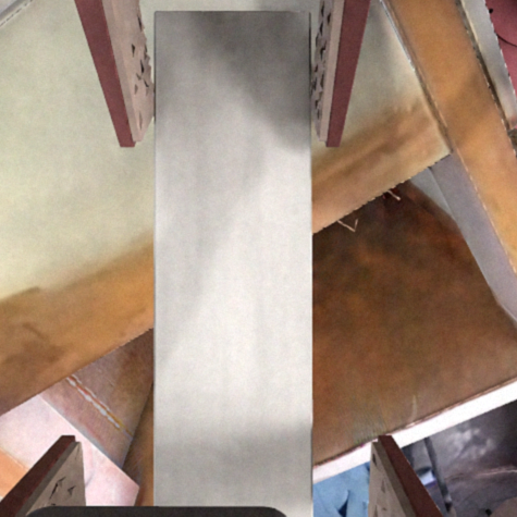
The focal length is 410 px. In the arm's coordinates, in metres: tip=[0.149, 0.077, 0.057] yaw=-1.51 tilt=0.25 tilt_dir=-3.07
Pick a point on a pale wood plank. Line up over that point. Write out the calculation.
Pale wood plank: pixel (262, 144)
Where the gripper would land: (229, 443)
Gap right in the picture ~ 0.009 m
Gap up in the picture ~ 0.078 m
Picture right, in the arm's axes = (cos(yaw), sin(yaw)) = (cos(-1.51), sin(-1.51)) = (0.061, -0.998)
Picture up, in the arm's axes = (-sin(yaw), cos(yaw)) = (0.998, 0.061)
Move = gap right * picture right + gap up * picture up = 0.009 * (0.061, -0.998) + 0.078 * (0.998, 0.061) = (0.078, -0.004) m
Target = tip + move = (0.149, 0.077) + (0.078, -0.004) = (0.227, 0.073) m
Distance to move = sqrt(0.078**2 + (-0.004)**2) = 0.078 m
Lined up to begin with (within 0.02 m)? 0.078 >= 0.02, so no
